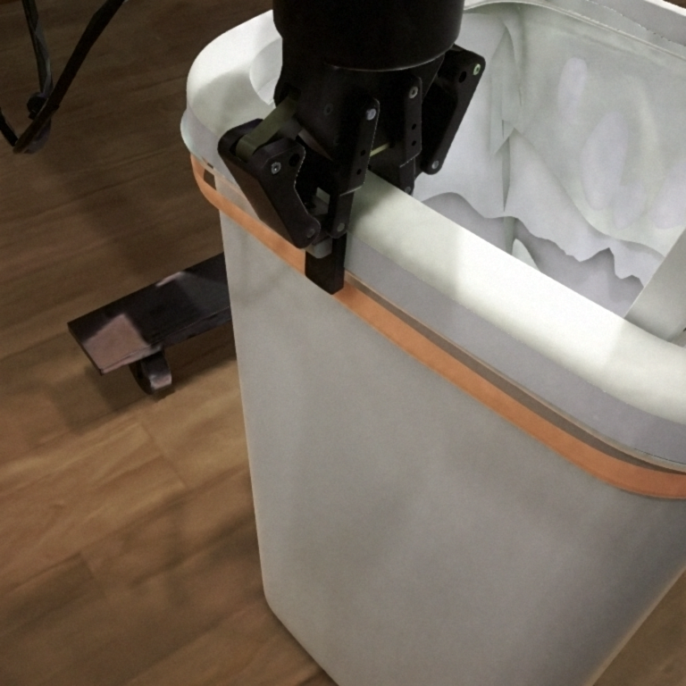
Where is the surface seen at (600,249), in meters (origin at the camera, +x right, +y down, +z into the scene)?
(0.196, -0.071, 0.655)

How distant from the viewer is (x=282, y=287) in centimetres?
49.9

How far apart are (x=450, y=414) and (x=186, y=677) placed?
508 mm

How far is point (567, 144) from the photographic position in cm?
63.8

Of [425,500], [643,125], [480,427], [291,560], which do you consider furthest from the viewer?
[291,560]

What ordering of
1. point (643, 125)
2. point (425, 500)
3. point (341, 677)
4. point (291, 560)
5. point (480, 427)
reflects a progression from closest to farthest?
point (480, 427) < point (425, 500) < point (643, 125) < point (291, 560) < point (341, 677)

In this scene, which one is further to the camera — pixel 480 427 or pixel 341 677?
pixel 341 677

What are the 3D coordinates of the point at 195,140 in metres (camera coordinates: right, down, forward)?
(-0.080, -0.110, 0.467)

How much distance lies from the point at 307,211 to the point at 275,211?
34 mm

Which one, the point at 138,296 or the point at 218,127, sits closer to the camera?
the point at 218,127

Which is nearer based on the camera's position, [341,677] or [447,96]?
[447,96]

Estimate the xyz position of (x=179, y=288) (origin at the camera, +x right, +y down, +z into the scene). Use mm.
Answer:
(-192, -65, 1012)

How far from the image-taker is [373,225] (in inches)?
15.15

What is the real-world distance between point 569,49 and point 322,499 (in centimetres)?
36.0

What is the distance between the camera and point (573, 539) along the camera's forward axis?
42.4cm

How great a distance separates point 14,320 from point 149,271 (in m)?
0.191

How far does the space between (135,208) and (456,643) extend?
91.9 centimetres

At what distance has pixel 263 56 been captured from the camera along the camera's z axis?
482 millimetres

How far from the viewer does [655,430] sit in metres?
0.331

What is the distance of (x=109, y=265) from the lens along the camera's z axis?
121.0 cm

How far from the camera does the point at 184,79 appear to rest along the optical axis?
1.576 meters

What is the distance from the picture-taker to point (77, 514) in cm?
92.9

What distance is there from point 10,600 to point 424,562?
50.7cm
